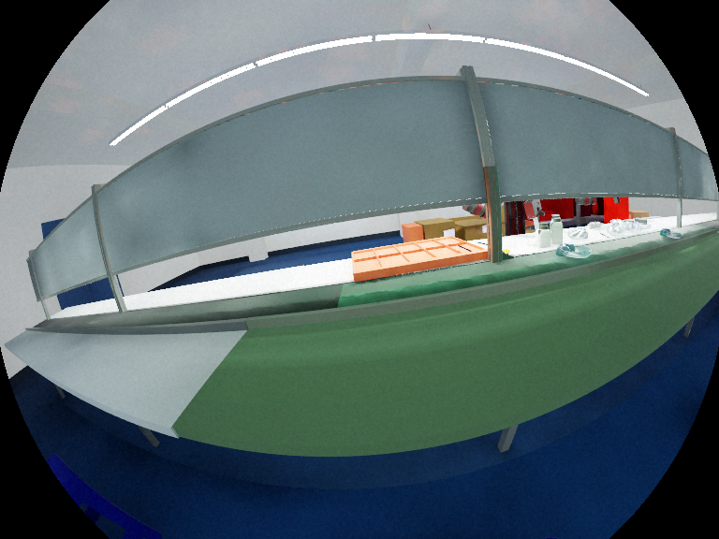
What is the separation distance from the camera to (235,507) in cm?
61.4

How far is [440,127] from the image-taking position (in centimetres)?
70.8

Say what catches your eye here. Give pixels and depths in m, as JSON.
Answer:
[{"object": "clear plastic shell", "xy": [580, 253], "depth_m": 0.637}, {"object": "orange tray", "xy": [424, 254], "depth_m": 0.985}]

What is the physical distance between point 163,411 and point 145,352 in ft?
1.105

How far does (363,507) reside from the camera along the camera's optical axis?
640 mm

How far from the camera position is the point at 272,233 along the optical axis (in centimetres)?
81.0

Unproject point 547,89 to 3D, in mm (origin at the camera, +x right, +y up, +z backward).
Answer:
(739, 709, -619)

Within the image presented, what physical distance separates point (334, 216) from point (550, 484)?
1286 mm

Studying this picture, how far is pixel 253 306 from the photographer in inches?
30.85

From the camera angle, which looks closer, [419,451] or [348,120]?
[348,120]

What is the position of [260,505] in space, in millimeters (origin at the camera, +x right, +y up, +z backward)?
(-395, -946, -642)

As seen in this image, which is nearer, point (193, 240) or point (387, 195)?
point (387, 195)

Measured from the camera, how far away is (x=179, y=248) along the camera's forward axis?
84.0cm

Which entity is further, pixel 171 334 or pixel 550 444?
pixel 550 444

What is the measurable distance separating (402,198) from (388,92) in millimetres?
367

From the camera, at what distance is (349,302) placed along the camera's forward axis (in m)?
0.694

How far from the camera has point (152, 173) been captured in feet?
2.477

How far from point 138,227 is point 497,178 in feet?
4.784
